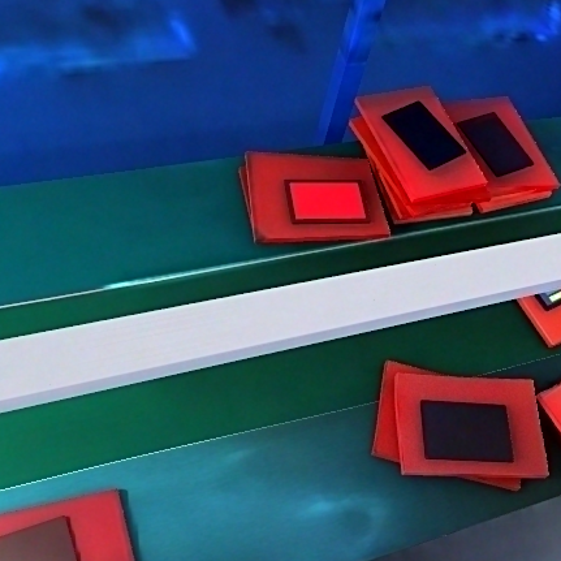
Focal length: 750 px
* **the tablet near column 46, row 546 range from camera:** 1.68m
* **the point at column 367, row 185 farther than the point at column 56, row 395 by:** 1.57m
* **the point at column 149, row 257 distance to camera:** 2.16m
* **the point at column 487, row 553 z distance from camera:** 2.64m
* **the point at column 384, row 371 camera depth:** 2.05m
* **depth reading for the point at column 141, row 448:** 1.86m
